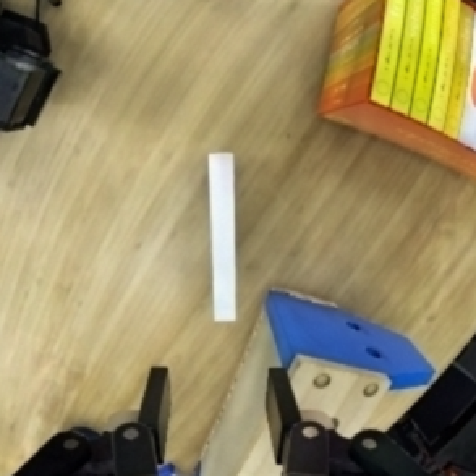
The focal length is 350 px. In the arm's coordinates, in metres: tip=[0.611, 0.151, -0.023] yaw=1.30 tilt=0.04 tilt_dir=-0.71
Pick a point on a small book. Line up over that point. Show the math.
Small book: pixel (431, 34)
Where the gripper would land: (217, 311)
Gap right in the image ≈ 0.127 m
Gap up in the image ≈ 0.181 m
Image right, in the arm's axes = (cos(yaw), sin(yaw)) = (cos(1.30), sin(1.30)) = (0.267, 0.964)
Image up, in the arm's axes = (-sin(yaw), cos(yaw)) = (-0.964, 0.267)
Move = gap right · image right + gap up · image up = 0.127 · (0.267, 0.964) + 0.181 · (-0.964, 0.267) = (-0.141, 0.171) m
New position = tip + move = (0.611, 0.151) + (-0.141, 0.171) = (0.470, 0.322) m
Length of the move = √((-0.141)² + 0.171²) = 0.222 m
Lined up to begin with (within 0.02 m)? 0.222 ≥ 0.02, so no
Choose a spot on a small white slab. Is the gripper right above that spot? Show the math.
Small white slab: pixel (224, 255)
Where the gripper would land: (217, 311)
Gap right in the image ≈ 0.003 m
Gap up in the image ≈ 0.036 m
Image right, in the arm's axes = (cos(yaw), sin(yaw)) = (cos(1.30), sin(1.30)) = (0.267, 0.964)
Image up, in the arm's axes = (-sin(yaw), cos(yaw)) = (-0.964, 0.267)
Move = gap right · image right + gap up · image up = 0.003 · (0.267, 0.964) + 0.036 · (-0.964, 0.267) = (-0.034, 0.013) m
New position = tip + move = (0.611, 0.151) + (-0.034, 0.013) = (0.577, 0.164) m
Length of the move = √((-0.034)² + 0.013²) = 0.036 m
Lined up (within 0.02 m)? 0.036 ≥ 0.02, so no
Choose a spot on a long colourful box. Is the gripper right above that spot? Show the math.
Long colourful box: pixel (345, 89)
Where the gripper would land: (217, 311)
Gap right in the image ≈ 0.082 m
Gap up in the image ≈ 0.141 m
Image right, in the arm's axes = (cos(yaw), sin(yaw)) = (cos(1.30), sin(1.30)) = (0.267, 0.964)
Image up, in the arm's axes = (-sin(yaw), cos(yaw)) = (-0.964, 0.267)
Move = gap right · image right + gap up · image up = 0.082 · (0.267, 0.964) + 0.141 · (-0.964, 0.267) = (-0.114, 0.117) m
New position = tip + move = (0.611, 0.151) + (-0.114, 0.117) = (0.497, 0.268) m
Length of the move = √((-0.114)² + 0.117²) = 0.163 m
Lined up (within 0.02 m)? 0.163 ≥ 0.02, so no
